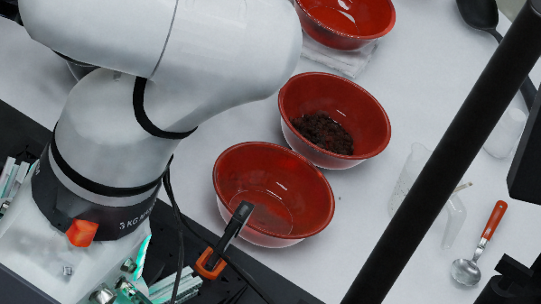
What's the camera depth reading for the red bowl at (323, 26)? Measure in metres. Around 2.27 m
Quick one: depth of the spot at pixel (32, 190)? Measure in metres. Around 1.54 m
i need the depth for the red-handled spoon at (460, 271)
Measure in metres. Around 2.10 m
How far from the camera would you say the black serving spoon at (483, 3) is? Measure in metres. Around 2.52 m
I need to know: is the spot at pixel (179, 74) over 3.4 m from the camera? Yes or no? No
